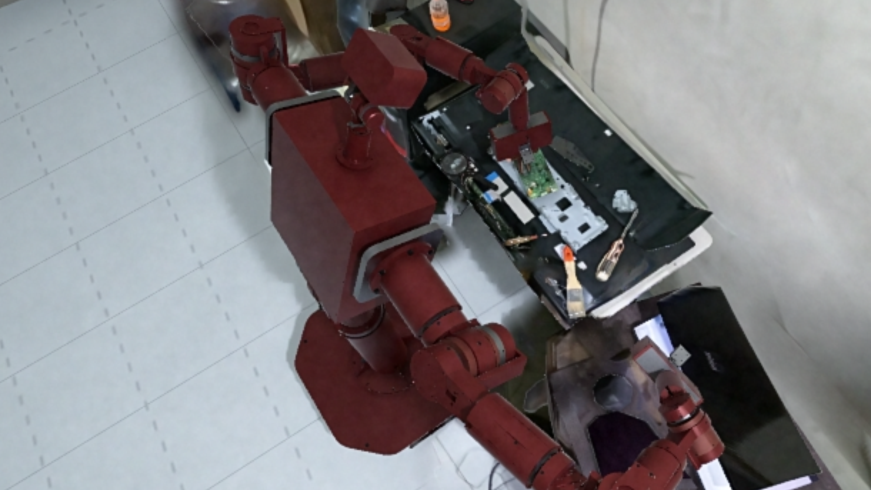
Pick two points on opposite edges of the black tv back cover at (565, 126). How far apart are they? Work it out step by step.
Actual size ≈ 74.1 cm
Endpoints: (488, 54), (684, 238)
Apparent size = √((684 − 488)² + (238 − 54)²) = 269 px
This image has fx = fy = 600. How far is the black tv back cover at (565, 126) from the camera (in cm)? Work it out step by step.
Distance = focal length × actual size ÷ apparent size = 600 × 74.1 ÷ 269 = 165.3 cm
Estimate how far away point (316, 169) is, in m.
1.001
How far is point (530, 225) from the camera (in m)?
1.538
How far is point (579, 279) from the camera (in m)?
1.476
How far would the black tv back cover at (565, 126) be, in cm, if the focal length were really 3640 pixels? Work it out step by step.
Distance = focal length × actual size ÷ apparent size = 3640 × 74.1 ÷ 269 = 1002.7 cm
